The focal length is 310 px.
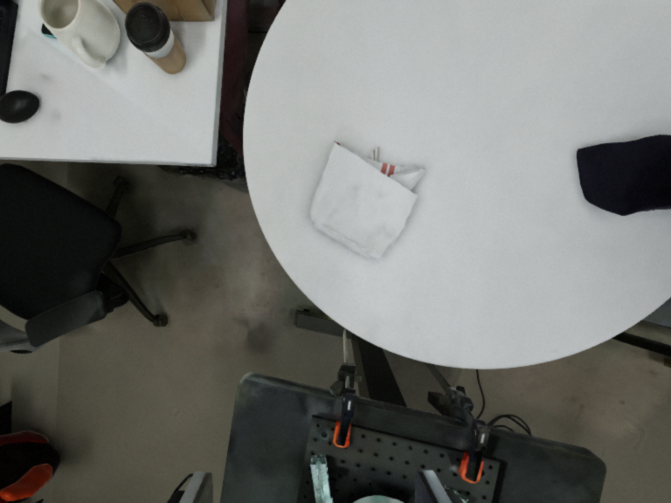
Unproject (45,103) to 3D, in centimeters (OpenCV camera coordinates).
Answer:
(-64.4, -32.8, 62.1)

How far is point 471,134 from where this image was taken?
2.045ft

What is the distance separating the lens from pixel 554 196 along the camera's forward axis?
0.628 meters

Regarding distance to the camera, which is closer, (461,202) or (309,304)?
(461,202)

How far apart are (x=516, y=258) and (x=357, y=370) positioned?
1.802ft

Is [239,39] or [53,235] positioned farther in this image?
[53,235]

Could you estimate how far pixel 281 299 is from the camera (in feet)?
4.532

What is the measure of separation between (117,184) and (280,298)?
0.898 metres

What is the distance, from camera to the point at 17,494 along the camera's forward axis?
1.018 metres

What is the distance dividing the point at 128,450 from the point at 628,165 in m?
2.041

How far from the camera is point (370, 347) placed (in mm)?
1034

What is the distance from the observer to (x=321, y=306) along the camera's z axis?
63.5cm

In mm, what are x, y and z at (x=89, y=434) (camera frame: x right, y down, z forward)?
(-1220, 905, 1405)

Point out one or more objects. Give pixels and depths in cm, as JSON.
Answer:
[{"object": "computer mouse", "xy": [11, 104], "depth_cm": 58.8}, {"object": "white cloth", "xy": [366, 187], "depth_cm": 59.7}, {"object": "dark garment", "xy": [660, 173], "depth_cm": 56.6}, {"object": "black orange bag", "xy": [10, 466], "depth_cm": 114.9}, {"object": "desk chair", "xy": [43, 285], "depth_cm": 87.9}, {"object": "white mug", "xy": [95, 38], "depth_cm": 55.5}]

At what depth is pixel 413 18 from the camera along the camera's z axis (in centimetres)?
61.5

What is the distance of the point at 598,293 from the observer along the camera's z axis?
2.082 feet

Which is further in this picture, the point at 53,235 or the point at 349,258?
the point at 53,235

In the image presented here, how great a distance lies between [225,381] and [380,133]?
1.285 metres
